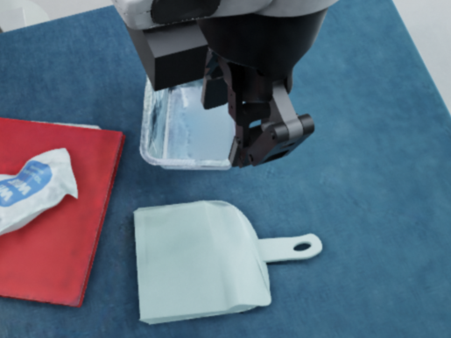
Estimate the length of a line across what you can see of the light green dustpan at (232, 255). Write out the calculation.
Real span ≈ 20.2 cm
Edge pixels: (137, 267), (322, 245)
Span in pixels = √((322 - 137)² + (267 - 245)²) = 186 px
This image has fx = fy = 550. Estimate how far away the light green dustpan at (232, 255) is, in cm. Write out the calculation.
Depth = focal length × real span / span in pixels = 550 × 20.2 / 186 = 59.7 cm
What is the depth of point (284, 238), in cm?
60.0
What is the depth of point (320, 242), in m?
0.59
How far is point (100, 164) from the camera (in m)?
0.65
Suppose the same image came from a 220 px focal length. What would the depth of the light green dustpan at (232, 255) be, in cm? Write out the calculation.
Depth = focal length × real span / span in pixels = 220 × 20.2 / 186 = 23.9 cm
